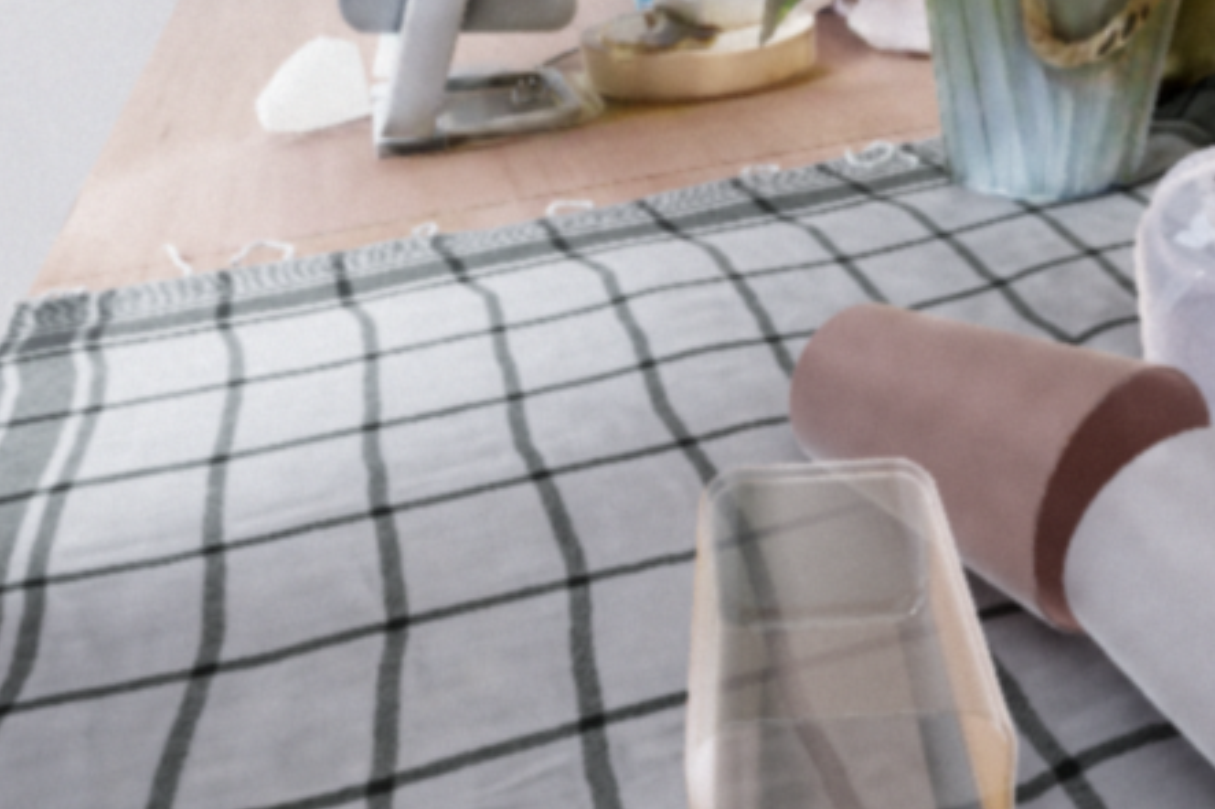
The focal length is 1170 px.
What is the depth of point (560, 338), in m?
0.505
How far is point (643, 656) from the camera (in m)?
0.327
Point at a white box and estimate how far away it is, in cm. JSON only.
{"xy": [708, 9], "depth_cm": 84.5}
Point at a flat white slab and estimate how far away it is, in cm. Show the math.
Position in the image: (322, 80)
Edge pixels: (255, 99), (364, 72)
Apparent size = √((364 - 255)² + (99 - 72)²) = 112 px
Physical size ≈ 7.7 cm
Distance = focal length × physical size / apparent size = 1170 × 7.7 / 112 = 80.4 cm
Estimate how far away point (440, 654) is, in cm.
33.4
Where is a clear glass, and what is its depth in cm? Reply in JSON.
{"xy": [920, 769], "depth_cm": 28.0}
